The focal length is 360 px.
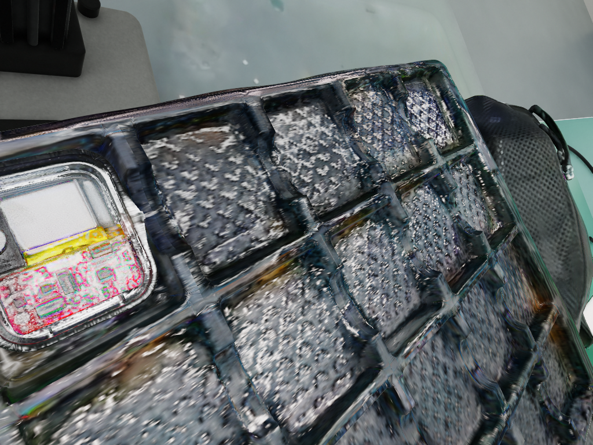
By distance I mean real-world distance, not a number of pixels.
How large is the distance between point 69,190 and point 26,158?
0.012 metres

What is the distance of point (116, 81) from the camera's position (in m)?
0.757

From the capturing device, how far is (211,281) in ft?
0.349

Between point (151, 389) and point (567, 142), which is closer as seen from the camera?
point (151, 389)

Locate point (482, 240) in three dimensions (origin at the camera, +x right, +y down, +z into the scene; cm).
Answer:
(9.8, 1.0, 19.2)

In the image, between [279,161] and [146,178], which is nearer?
[146,178]

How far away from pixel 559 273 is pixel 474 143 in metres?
0.177

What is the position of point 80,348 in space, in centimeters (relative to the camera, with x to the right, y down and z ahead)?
(-5.3, 3.1, 9.0)

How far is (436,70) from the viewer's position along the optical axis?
224 millimetres

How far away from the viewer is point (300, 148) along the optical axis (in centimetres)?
15.0

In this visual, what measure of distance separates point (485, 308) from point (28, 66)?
0.798 m

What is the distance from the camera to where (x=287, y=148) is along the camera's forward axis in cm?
14.6

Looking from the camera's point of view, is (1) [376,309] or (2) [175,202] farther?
(1) [376,309]

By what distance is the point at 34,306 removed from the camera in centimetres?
8.5

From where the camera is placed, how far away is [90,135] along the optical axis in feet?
0.326

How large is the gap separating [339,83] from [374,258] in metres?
0.079

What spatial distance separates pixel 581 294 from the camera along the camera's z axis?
330 mm

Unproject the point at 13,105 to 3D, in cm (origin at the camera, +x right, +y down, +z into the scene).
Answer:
(-49.7, -20.4, 63.9)

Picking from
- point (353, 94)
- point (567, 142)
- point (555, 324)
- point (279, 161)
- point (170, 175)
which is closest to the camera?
point (170, 175)

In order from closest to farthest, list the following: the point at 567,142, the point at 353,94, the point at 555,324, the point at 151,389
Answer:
1. the point at 151,389
2. the point at 353,94
3. the point at 555,324
4. the point at 567,142

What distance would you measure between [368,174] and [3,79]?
0.761 meters

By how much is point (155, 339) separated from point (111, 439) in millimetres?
24

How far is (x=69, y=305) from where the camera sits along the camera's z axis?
0.293ft
